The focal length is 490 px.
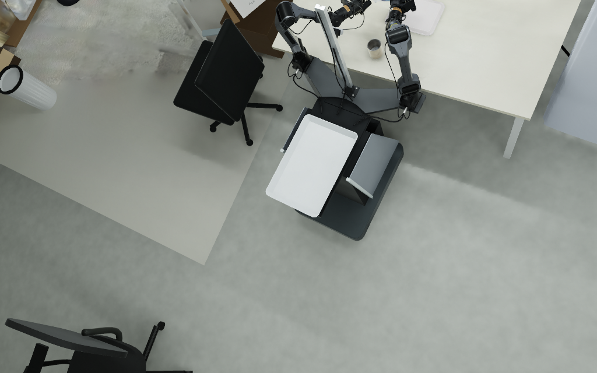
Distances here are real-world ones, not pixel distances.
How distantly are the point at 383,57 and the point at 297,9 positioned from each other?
1.824 ft

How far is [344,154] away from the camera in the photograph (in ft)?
7.83

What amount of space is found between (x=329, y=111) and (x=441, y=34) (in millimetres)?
665

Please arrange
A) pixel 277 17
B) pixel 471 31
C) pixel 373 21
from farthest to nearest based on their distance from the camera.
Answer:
pixel 373 21, pixel 471 31, pixel 277 17

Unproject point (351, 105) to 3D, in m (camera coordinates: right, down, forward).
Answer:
(0.267, -0.407, 2.444)

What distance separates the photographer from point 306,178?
2.41 m

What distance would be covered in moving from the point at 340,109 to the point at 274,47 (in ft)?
1.83

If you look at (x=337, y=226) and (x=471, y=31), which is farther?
(x=337, y=226)

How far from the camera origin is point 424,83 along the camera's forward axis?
2378 mm

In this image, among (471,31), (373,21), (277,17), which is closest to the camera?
(277,17)

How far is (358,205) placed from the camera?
296.2cm

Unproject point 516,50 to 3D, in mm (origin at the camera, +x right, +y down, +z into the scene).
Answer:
(1021, -638, 2288)

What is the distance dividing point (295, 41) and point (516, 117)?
3.662 feet

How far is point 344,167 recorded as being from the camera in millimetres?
2373

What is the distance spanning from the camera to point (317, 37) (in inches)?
103.07

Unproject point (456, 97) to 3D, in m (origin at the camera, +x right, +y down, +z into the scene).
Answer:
(0.748, -0.425, 2.316)

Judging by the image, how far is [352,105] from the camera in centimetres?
244.3

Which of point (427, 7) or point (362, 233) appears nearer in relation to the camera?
point (427, 7)

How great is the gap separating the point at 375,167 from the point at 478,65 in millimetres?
755

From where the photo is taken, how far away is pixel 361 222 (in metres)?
2.93

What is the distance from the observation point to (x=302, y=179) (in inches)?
94.89

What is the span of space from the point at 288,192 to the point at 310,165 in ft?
0.57

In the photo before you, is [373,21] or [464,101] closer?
[464,101]
